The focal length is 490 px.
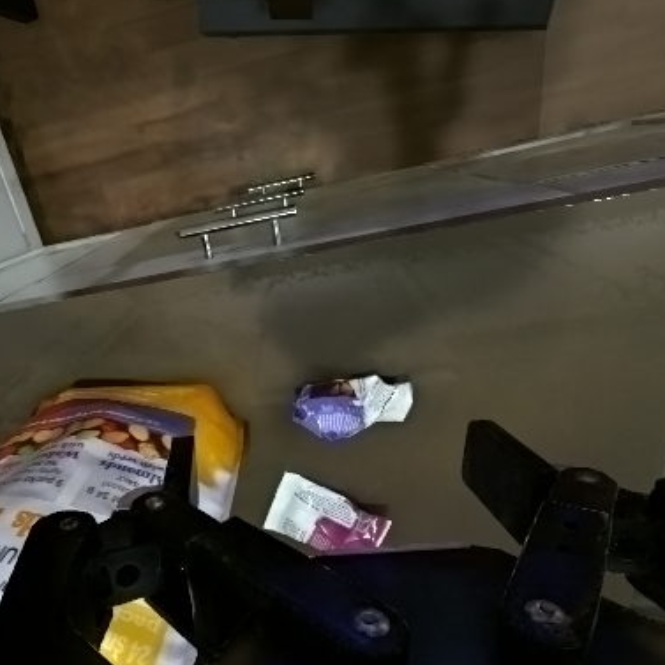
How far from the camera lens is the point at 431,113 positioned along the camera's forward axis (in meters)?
1.274

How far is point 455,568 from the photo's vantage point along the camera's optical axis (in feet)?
0.293

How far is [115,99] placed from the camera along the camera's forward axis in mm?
1199

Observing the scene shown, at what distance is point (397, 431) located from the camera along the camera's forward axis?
0.480 m

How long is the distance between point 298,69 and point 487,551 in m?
1.277

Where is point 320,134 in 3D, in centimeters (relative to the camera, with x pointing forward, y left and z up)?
(126.4, 6.1, 42.3)

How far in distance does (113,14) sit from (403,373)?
3.735 ft

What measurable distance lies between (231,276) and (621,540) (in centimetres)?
35.1

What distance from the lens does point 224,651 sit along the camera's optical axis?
0.066m

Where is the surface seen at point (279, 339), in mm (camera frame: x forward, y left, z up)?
(443, 55, -14)

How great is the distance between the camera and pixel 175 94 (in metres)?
1.209

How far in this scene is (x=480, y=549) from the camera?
0.096 m

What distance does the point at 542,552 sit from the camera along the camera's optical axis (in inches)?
3.38

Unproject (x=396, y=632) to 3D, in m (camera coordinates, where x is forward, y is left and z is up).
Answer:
(0.065, -0.008, -0.043)

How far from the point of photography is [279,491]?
48.7cm
